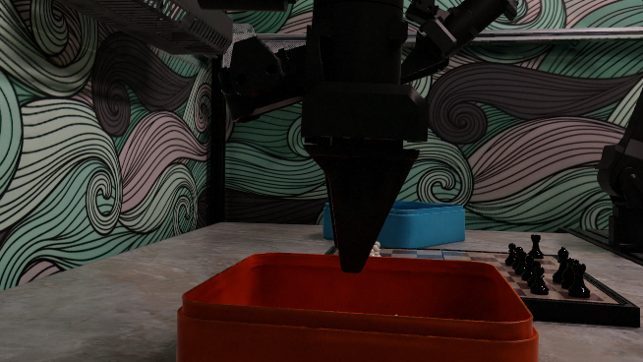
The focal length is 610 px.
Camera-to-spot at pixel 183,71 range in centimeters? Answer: It's about 121.1 cm away.
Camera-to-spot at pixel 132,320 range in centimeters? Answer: It's about 50.4 cm away.
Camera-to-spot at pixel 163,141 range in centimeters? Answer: It's about 113.0 cm away.
